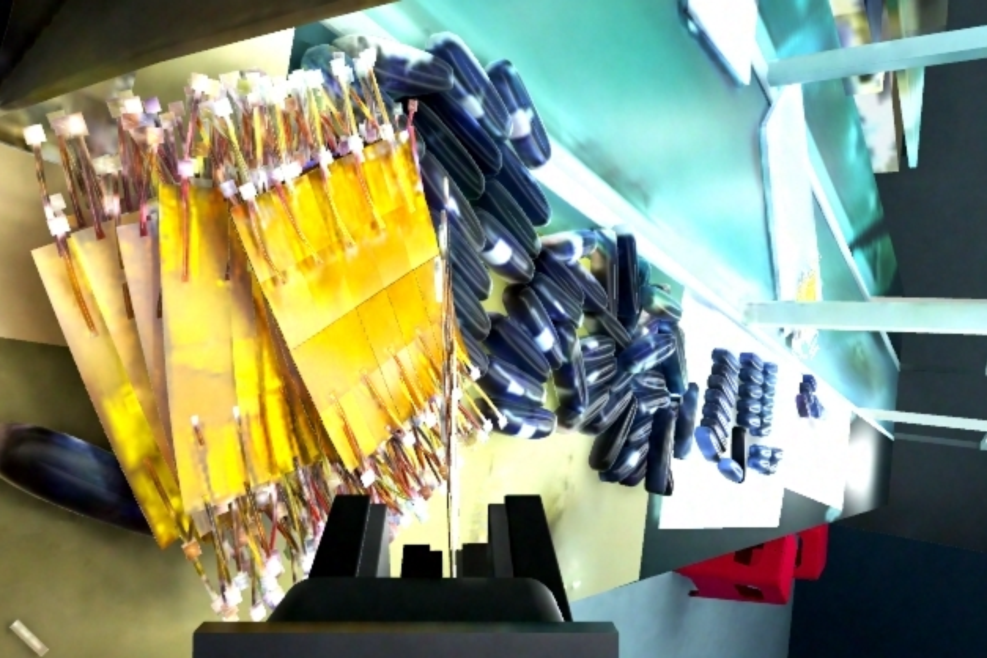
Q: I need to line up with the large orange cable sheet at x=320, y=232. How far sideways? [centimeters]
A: left by 6.3 centimeters
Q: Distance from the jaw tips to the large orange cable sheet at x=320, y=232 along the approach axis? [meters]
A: 0.239 meters
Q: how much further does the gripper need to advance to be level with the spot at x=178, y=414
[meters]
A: 0.173 meters
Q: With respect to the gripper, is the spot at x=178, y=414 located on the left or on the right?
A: left
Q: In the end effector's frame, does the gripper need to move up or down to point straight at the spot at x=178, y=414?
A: down
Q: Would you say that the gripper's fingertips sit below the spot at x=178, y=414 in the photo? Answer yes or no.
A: yes
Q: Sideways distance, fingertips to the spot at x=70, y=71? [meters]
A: left by 0.130 meters
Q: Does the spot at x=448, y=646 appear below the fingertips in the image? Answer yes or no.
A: yes
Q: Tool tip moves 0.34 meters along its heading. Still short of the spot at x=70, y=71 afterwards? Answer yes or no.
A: no
